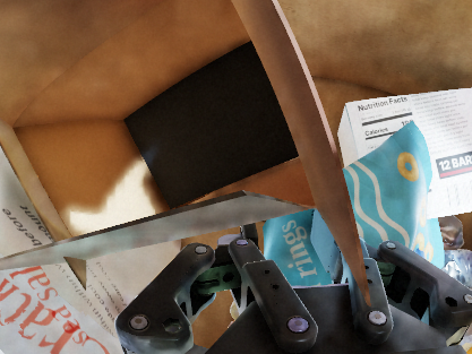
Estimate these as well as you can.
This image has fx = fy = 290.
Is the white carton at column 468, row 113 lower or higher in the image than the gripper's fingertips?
higher
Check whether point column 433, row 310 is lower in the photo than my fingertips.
yes
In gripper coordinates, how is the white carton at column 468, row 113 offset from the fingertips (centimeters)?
right: 17.8 cm, up: 8.5 cm and forward: 4.3 cm
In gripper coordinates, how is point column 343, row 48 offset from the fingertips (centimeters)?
right: 8.0 cm, up: 13.1 cm and forward: 12.5 cm
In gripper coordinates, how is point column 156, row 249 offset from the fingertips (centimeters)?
left: 11.6 cm, down: 9.5 cm and forward: 12.2 cm
